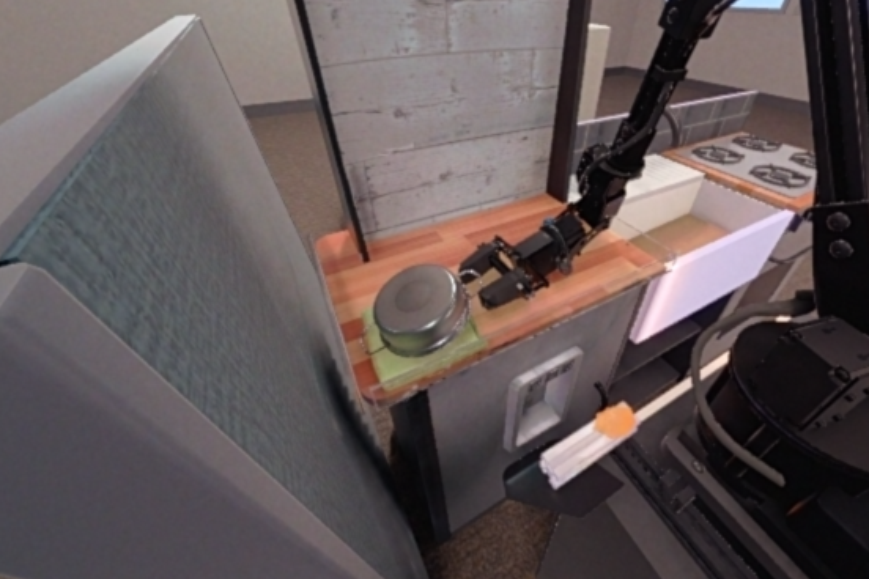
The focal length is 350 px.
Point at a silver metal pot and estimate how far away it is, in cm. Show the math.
Location: (430, 312)
Opposite edges: (403, 356), (439, 266)
Size in the image = √((439 − 403)² + (356 − 266)²) = 97 px
True size ≈ 9.3 cm
Distance = focal length × true size / size in the image = 350 × 9.3 / 97 = 33.6 cm
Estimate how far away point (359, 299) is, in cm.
40.4
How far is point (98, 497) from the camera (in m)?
0.08
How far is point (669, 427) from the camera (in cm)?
33.3
